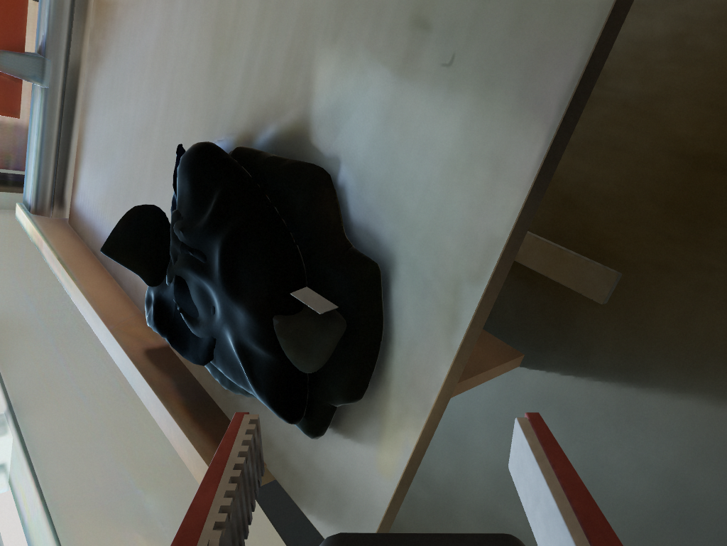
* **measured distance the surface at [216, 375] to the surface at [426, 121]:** 376 millimeters
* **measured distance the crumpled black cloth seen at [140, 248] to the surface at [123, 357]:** 213 millimeters
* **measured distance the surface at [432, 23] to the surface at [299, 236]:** 214 millimeters
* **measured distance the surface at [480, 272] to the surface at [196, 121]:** 456 millimeters
